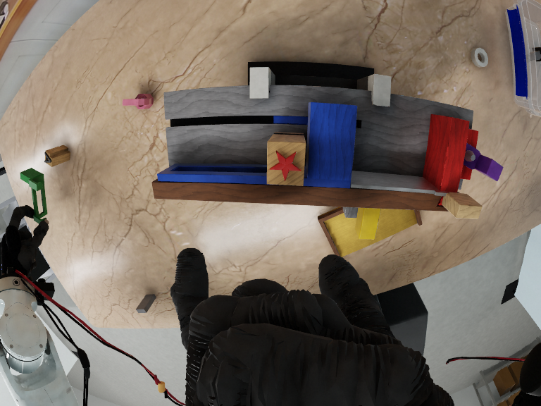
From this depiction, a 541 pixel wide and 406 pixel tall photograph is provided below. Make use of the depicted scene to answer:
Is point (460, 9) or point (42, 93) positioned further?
point (42, 93)

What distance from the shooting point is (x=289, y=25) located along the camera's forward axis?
268 millimetres

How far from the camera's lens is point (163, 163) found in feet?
1.186

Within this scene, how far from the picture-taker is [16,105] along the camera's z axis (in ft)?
1.111

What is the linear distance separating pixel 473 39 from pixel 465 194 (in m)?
0.301

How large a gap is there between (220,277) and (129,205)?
0.213 m

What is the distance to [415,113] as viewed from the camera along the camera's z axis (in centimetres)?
16.7

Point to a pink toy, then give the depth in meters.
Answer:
(139, 101), 0.283 meters

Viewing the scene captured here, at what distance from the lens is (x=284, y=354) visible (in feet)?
0.116

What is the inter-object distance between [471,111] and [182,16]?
373 millimetres

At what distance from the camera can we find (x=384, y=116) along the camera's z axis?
17.1cm

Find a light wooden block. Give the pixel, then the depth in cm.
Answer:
[469, 209], 13.5 cm

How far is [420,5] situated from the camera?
0.748 feet

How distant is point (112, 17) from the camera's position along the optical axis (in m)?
0.270

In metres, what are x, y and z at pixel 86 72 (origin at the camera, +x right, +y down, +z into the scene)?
(-0.322, -0.227, 0.310)

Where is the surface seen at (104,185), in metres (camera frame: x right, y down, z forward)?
(-0.307, -0.032, 0.390)

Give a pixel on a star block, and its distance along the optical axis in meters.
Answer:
(281,150), 0.140 meters

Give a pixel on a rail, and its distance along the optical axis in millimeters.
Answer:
[358, 197], 166 millimeters

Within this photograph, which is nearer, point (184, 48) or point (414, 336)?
point (184, 48)

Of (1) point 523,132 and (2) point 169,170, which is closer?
(2) point 169,170

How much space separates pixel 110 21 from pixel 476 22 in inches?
23.12
